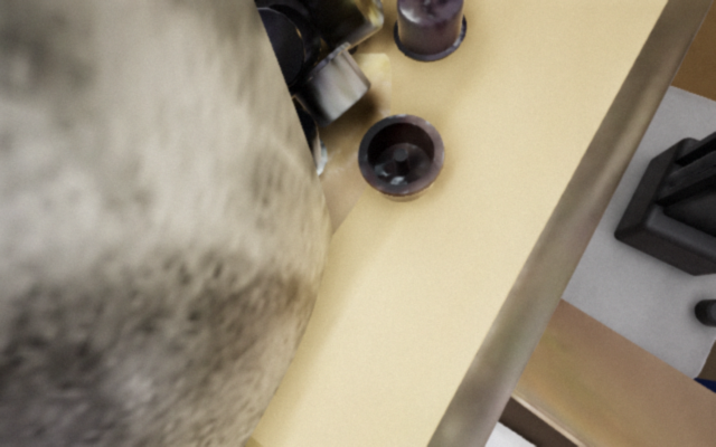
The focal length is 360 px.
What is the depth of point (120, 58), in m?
0.04
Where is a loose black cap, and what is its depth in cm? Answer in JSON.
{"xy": [387, 162], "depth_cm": 9.5}
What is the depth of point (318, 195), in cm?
7.5
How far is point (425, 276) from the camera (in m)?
0.09
